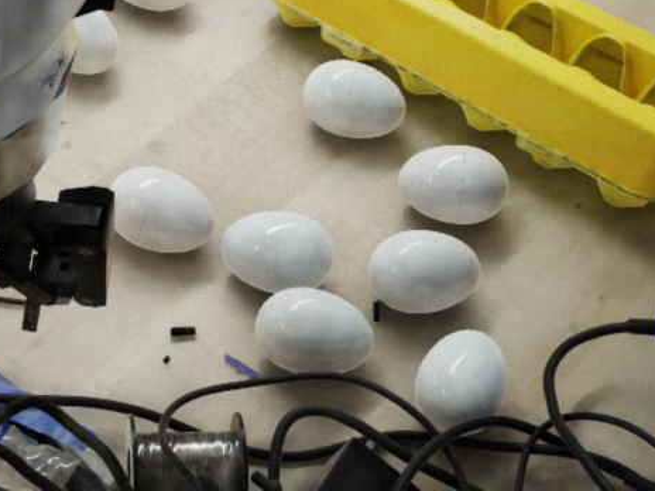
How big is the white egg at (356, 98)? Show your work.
Actual span ≈ 6.0 cm
Endpoints: (303, 98), (403, 98)
Span in the image = 403 - 303 = 100 px
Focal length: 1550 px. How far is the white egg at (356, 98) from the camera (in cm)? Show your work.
Depth = focal length × actual span / span in the image = 1550 × 6.0 / 100 = 93.0 cm
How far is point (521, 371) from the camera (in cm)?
83.8
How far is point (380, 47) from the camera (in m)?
0.953
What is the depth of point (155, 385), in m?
0.819
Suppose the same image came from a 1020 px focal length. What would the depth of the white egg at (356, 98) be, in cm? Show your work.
Depth = focal length × actual span / span in the image = 1020 × 6.0 / 100 = 61.2 cm
